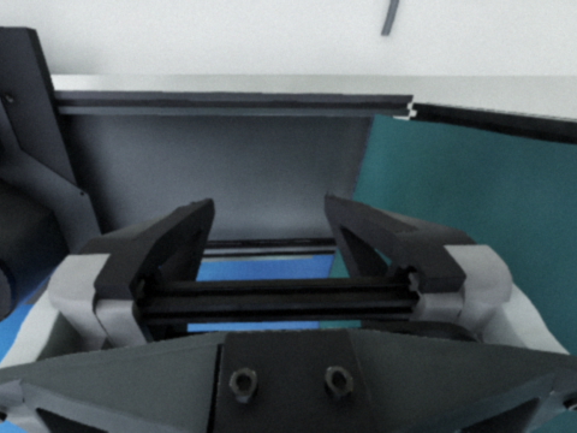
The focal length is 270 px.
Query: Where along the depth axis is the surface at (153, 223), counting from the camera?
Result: It's about 107 millimeters away.
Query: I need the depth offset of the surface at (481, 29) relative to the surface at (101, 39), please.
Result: Around 64 millimeters deeper.
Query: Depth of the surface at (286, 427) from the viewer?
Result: That's 40 millimeters.
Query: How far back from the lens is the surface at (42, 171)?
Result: Looks like 231 millimeters.
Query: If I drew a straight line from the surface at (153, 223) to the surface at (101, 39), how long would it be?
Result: 246 millimeters or so.
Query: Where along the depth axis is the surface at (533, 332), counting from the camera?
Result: Around 81 millimeters.
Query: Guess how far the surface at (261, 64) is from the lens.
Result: I'd estimate 272 millimeters.
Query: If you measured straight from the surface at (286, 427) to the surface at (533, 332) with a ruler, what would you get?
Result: About 77 millimeters, straight-line.
